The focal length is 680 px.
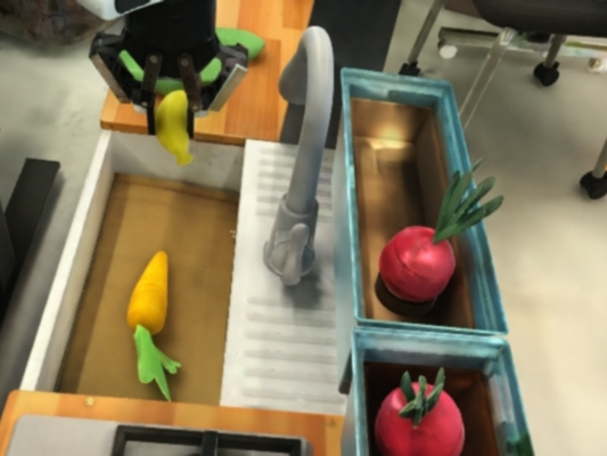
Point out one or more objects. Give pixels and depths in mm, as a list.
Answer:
- yellow toy food (166, 136): 646 mm
- red radish (411, 258): 466 mm
- carrot (147, 311): 644 mm
- tap lever (287, 254): 583 mm

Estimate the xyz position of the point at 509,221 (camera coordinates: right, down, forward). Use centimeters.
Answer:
(47.3, -1.4, 157.9)

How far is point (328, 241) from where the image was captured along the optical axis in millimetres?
679

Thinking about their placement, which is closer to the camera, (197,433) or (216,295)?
(197,433)

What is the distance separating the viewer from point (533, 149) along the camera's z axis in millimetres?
1773

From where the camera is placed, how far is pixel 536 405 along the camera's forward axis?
1263 millimetres

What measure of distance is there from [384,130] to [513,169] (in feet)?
3.846

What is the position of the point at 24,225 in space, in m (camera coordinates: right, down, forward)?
(-0.533, -0.005, 1.295)

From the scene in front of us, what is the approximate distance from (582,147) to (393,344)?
1576 mm

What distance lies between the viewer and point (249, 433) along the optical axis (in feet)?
1.697

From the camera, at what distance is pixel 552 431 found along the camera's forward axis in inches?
48.51

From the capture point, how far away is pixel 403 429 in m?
0.378

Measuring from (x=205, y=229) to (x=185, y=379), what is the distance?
0.643ft

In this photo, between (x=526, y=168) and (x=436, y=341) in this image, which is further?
(x=526, y=168)

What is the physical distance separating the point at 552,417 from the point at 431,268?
924 mm

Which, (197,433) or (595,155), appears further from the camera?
(595,155)

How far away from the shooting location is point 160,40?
0.536 metres

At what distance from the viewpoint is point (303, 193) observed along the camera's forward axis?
575 millimetres
